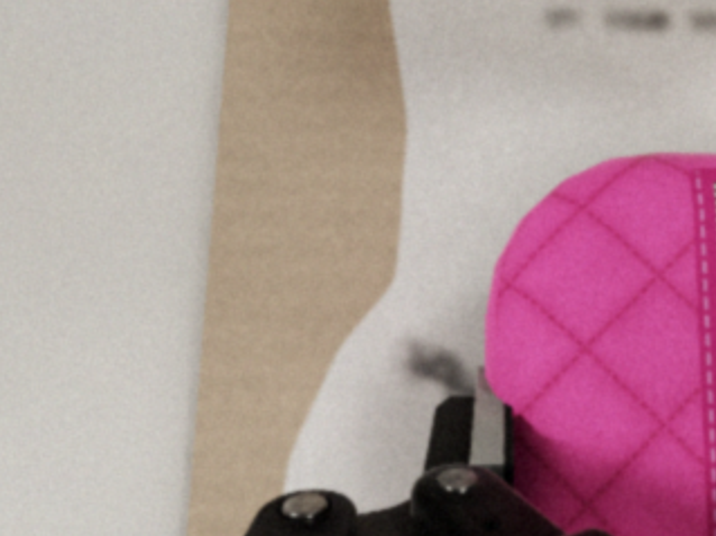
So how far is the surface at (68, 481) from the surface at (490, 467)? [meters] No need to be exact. Around 0.10 m.
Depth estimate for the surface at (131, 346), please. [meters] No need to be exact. About 0.20 m from the camera.
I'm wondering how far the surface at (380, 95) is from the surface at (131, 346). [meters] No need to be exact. Approximately 0.07 m.
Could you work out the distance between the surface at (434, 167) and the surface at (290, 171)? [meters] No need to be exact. I'd say 0.03 m.
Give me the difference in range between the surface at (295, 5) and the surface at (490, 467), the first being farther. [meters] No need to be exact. The surface at (295, 5) is 0.09 m farther back.
